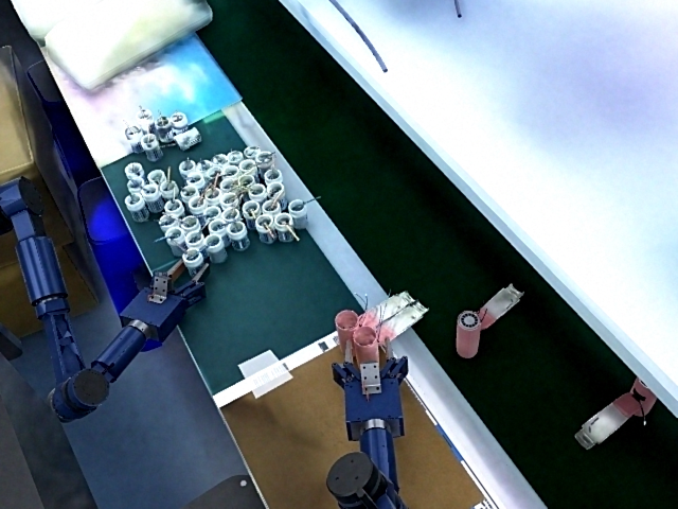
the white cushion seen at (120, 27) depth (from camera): 1.77 meters
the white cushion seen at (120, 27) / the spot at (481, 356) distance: 1.19 meters
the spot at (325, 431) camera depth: 1.18 meters
